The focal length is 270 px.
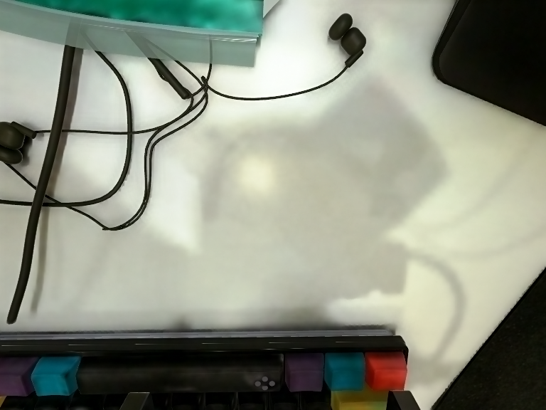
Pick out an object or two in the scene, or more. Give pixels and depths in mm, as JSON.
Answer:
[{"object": "black earphones", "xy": [348, 44], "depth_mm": 126}]

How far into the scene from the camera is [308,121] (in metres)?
0.143

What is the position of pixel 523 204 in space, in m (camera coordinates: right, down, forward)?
(0.147, 0.000, 0.158)

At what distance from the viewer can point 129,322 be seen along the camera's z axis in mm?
173

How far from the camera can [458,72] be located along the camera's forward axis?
0.134m

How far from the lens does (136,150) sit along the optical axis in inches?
5.71

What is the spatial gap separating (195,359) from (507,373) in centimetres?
21.1

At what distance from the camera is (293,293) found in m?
0.170

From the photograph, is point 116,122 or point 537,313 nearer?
point 116,122

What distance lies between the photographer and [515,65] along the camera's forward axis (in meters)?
0.132

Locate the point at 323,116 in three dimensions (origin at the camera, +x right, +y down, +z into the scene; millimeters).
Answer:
(26, -47, 143)

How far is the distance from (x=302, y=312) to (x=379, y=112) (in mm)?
128

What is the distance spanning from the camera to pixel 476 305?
6.91 inches

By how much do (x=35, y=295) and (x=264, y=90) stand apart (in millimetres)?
184

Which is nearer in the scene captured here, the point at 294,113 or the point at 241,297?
the point at 294,113

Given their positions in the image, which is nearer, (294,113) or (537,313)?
(294,113)

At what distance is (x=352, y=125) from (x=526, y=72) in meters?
0.086

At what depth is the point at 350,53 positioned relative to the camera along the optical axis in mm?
128
